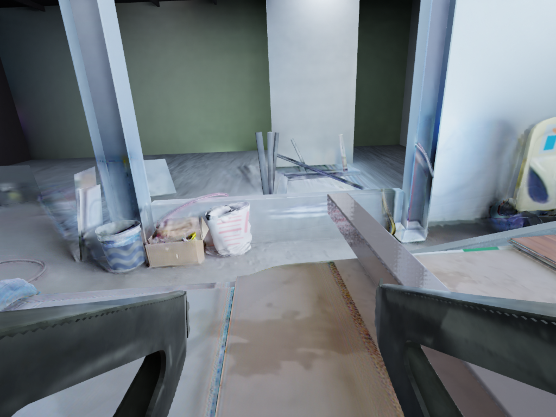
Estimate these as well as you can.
From where this photo was taken, how far away is the point at (320, 390) in centimetres? Leave out the unit. -> 30.1
Looking at this photo, what's the depth of the crumpled grey blue cloth at (13, 289) in centimetres? Leave out the unit. -> 49.9
Who is nearer to the camera, the long brown wooden plank at (538, 250) or the long grey bar at (457, 244)? -> long brown wooden plank
Is the point at (241, 276) or the point at (479, 404) the nearer one? -> point at (479, 404)
depth of the point at (361, 218)
Measure in centimetres. Leave out the unit. -> 59.2
